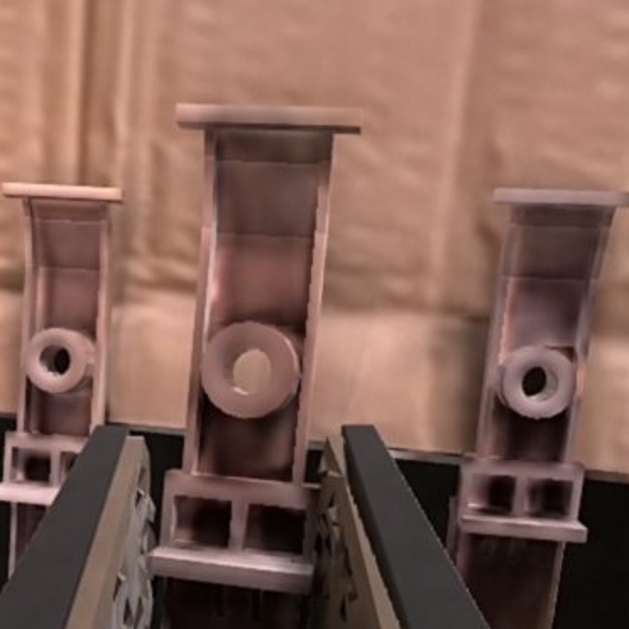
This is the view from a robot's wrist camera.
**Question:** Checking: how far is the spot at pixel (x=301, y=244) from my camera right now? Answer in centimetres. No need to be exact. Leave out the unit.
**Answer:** 10

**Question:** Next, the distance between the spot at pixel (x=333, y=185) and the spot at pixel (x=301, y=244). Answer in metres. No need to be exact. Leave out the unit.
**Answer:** 0.05

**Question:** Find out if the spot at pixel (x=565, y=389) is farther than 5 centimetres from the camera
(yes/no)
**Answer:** yes

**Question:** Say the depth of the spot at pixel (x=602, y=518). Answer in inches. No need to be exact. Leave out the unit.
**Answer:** 18

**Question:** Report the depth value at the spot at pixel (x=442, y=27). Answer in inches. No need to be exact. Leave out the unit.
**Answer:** 5

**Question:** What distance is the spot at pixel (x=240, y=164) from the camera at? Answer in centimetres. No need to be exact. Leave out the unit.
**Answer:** 9

